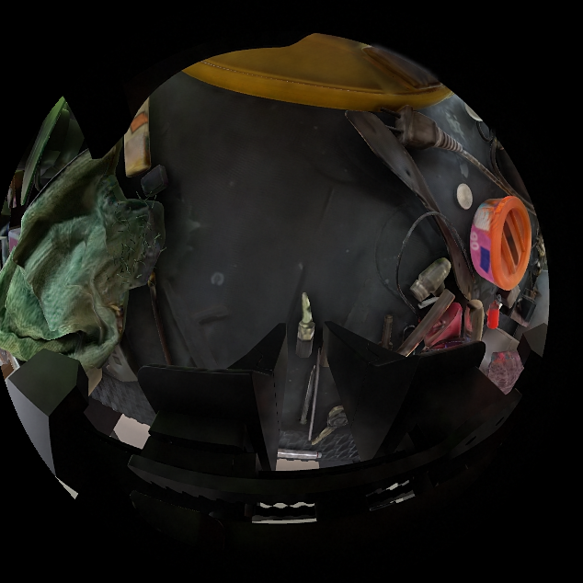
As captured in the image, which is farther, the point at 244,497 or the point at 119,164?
the point at 119,164

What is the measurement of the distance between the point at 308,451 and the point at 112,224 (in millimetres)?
256

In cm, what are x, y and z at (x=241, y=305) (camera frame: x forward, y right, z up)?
(12.2, -3.0, -0.9)

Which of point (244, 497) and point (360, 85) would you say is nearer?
point (244, 497)

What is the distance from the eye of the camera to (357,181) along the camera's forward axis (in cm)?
10.0

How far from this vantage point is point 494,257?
0.089m

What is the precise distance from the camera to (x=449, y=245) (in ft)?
0.339

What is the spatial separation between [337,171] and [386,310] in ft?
0.303

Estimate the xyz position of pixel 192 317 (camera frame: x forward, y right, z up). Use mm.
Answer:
(122, -64, -17)

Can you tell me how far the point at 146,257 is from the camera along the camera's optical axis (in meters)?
0.078

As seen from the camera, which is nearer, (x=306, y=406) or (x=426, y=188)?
(x=426, y=188)

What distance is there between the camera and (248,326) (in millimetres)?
127

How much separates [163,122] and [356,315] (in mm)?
175

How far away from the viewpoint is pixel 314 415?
0.155m

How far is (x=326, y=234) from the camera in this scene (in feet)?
0.362

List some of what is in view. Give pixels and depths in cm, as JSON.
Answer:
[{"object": "thin reddish-brown rod", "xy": [169, 362], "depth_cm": 12.9}, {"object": "small coin", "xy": [462, 196], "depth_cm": 10.0}, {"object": "power plug", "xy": [428, 132], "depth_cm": 7.4}, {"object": "orange round container", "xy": [509, 219], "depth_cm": 8.3}]

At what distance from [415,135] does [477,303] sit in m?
0.119

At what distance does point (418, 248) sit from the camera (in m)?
0.115
